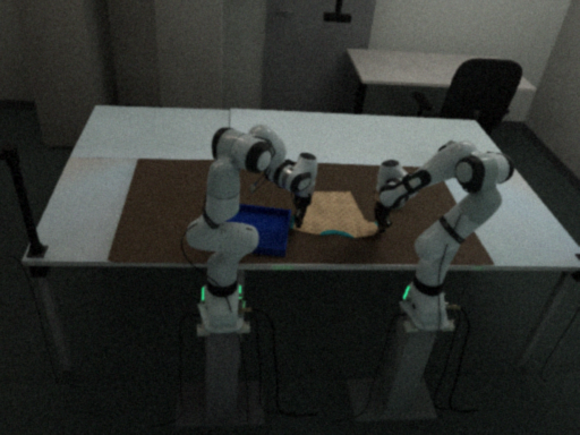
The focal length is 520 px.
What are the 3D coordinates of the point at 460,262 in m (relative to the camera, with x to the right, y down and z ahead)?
(0.735, 0.193, 2.231)

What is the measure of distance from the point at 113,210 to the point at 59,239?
27.7 cm

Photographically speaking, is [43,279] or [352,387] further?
[352,387]

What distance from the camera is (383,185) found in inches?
82.94

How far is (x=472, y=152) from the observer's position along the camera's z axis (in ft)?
5.769

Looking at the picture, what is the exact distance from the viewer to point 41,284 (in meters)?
2.157

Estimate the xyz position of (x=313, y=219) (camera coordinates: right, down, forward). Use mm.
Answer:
(107, 8, 2382)

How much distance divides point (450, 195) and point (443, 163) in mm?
887

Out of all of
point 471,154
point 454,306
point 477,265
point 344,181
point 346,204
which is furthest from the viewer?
point 344,181

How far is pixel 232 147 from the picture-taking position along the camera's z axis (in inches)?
65.97

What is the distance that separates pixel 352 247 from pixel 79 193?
128.0 centimetres

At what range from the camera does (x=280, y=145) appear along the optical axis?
1.808 metres

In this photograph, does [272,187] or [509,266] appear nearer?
[509,266]

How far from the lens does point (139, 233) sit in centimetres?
220.0

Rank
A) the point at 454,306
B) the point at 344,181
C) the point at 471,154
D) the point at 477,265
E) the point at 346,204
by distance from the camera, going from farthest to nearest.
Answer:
the point at 344,181 → the point at 346,204 → the point at 477,265 → the point at 454,306 → the point at 471,154

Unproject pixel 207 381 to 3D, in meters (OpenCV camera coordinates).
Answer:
(-0.343, 0.683, 2.160)

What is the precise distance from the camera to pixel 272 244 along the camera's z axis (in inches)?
87.15

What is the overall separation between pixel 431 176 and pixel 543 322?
47.87 inches

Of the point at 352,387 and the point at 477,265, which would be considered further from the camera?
the point at 352,387

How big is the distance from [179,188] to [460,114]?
212.0 cm

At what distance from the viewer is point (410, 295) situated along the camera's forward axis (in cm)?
208.0

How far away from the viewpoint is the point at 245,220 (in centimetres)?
233.2

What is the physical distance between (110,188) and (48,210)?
294 mm
